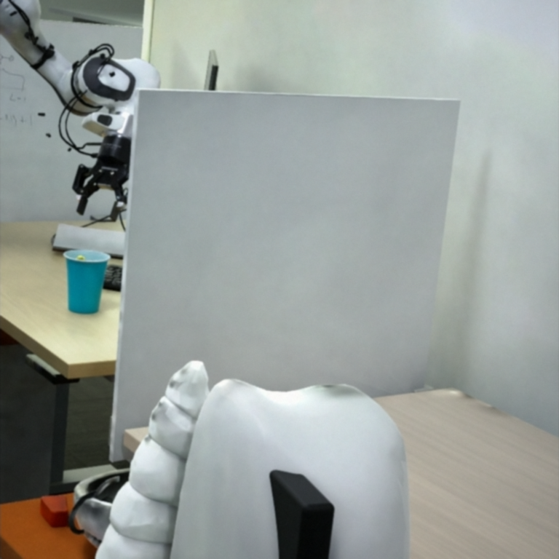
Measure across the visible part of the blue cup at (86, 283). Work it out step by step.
True size ≈ 14.0 cm
Edge pixels: (86, 250), (86, 314)
Apparent size = 314 - 250 = 64 px
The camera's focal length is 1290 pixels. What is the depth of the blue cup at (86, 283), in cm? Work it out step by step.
Distance from the camera = focal length · true size / apparent size = 1290 · 14.0 / 64 = 282.2 cm
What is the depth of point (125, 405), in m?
2.166
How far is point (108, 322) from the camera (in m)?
2.608
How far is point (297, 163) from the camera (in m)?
2.256
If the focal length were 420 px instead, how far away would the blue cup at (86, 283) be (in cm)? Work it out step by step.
Distance from the camera = focal length · true size / apparent size = 420 · 14.0 / 64 = 91.9 cm
